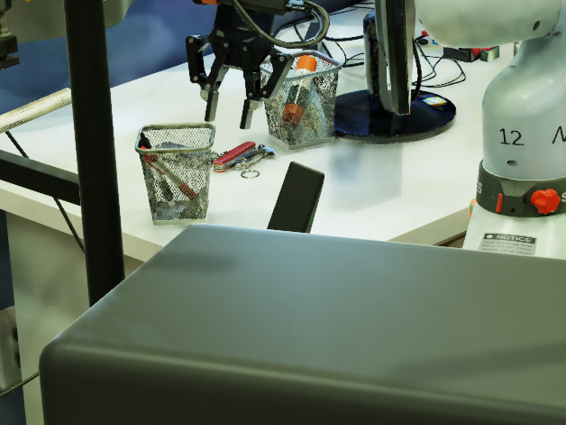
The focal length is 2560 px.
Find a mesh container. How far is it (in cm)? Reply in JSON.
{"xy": [167, 218], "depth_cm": 328.4}
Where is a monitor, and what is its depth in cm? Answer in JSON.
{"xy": [375, 109], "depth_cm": 354.7}
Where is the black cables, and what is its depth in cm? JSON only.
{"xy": [418, 82], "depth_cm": 353.1}
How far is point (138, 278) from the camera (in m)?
2.44
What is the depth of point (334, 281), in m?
2.39
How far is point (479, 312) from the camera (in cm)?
230.1
